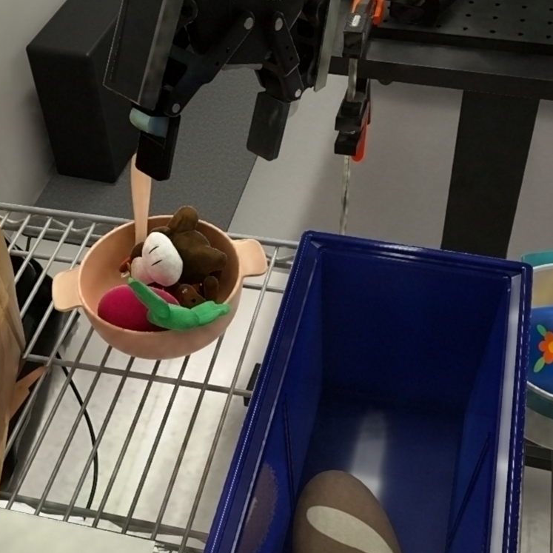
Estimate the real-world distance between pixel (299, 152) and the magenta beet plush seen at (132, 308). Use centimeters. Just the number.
143.1

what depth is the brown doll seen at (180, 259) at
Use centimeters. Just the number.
65.5

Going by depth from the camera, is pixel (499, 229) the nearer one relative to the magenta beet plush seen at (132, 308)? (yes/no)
no

